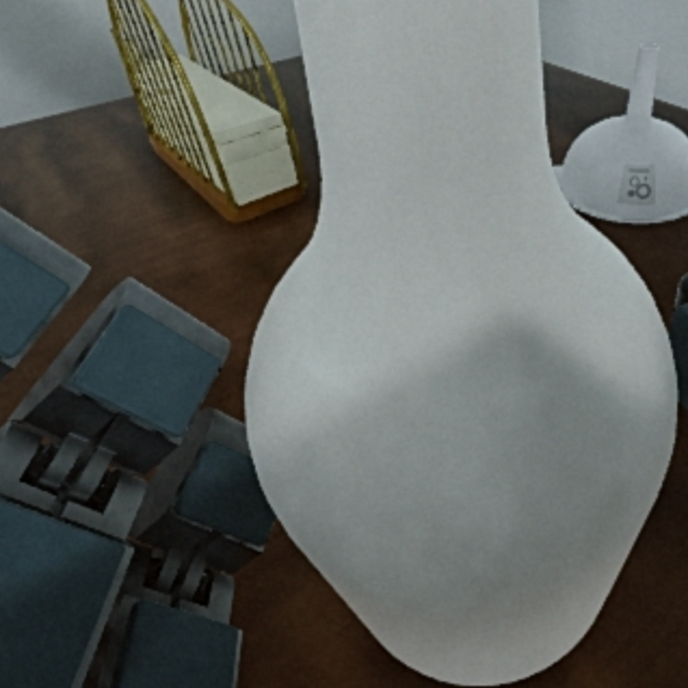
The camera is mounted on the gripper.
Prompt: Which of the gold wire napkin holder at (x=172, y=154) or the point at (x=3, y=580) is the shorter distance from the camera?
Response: The point at (x=3, y=580)

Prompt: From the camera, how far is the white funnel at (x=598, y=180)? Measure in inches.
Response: 11.1 in

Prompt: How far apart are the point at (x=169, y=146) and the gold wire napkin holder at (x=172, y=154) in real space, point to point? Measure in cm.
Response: 0.5 cm

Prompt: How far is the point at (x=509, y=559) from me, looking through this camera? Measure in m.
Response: 0.091 m

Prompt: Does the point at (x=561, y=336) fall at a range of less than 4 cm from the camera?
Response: No

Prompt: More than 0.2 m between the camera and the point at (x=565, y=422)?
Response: No

